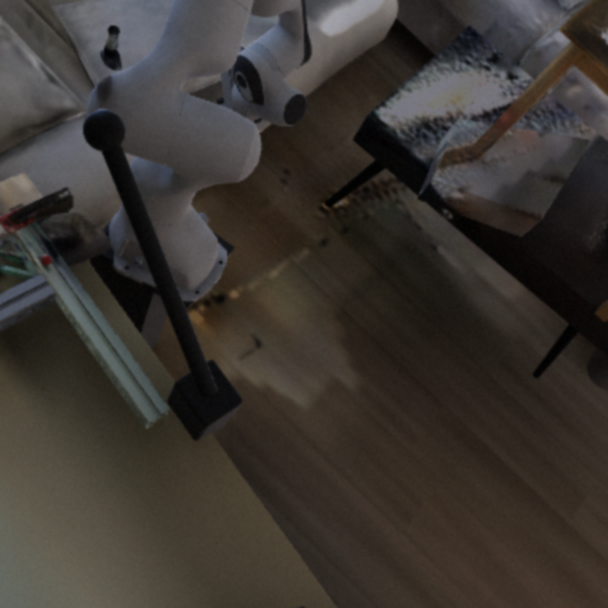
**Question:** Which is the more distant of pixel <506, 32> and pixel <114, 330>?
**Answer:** Pixel <506, 32>.

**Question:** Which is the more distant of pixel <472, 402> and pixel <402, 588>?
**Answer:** Pixel <472, 402>.

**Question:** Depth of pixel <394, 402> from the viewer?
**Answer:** 212 centimeters.

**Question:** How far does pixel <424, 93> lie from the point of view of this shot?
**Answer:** 205 centimeters.

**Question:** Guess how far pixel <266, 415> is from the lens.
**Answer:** 198 centimeters.

